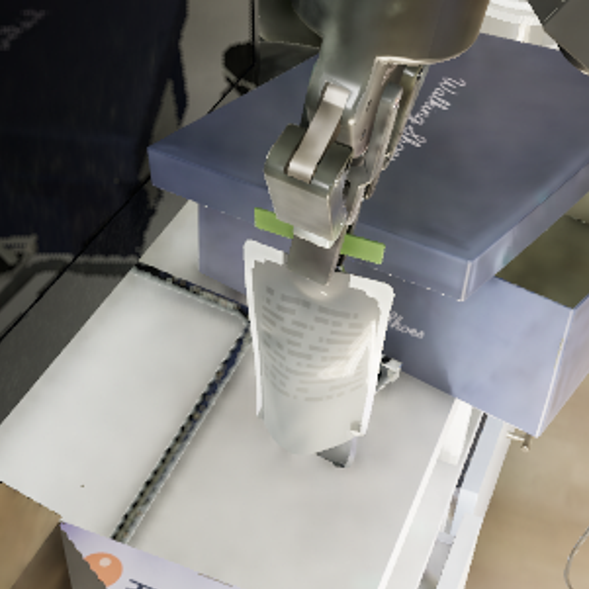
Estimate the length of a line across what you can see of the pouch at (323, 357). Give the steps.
Real size ≈ 6.5 cm
Edge pixels: (252, 343), (377, 368)
Size in the image = √((377 − 252)² + (368 − 343)²) = 127 px
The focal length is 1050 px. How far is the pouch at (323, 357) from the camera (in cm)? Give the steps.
Depth = focal length × real size ÷ size in the image = 1050 × 6.5 ÷ 127 = 53.7 cm
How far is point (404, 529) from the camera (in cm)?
67.7
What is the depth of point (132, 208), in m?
0.776
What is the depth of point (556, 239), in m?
0.903
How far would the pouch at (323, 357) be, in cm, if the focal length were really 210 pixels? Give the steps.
Depth = focal length × real size ÷ size in the image = 210 × 6.5 ÷ 127 = 10.7 cm
